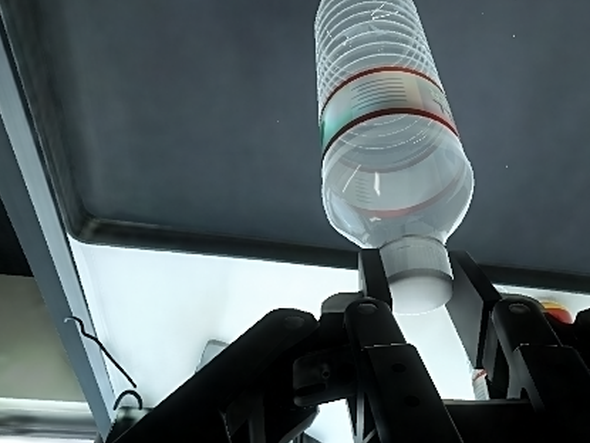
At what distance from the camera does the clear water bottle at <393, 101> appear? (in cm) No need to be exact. 18
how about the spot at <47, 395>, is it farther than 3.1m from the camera no
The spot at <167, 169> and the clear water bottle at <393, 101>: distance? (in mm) 272
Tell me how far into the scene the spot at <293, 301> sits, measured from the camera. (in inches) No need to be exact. 22
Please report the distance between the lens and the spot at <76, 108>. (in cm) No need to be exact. 37
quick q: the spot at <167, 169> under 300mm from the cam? no
